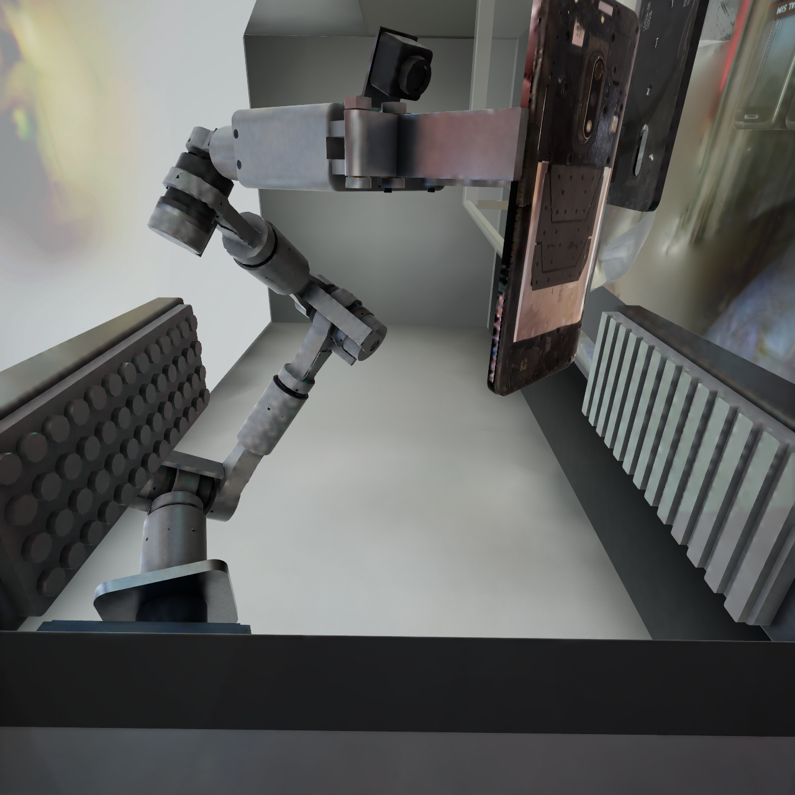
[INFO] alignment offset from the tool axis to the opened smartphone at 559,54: 2.2 inches to the right, 2.7 inches up.
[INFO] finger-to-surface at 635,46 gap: 7.6 inches.
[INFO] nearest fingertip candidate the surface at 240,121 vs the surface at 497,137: The surface at 497,137.
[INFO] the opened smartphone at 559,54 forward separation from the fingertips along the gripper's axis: 4.1 inches.
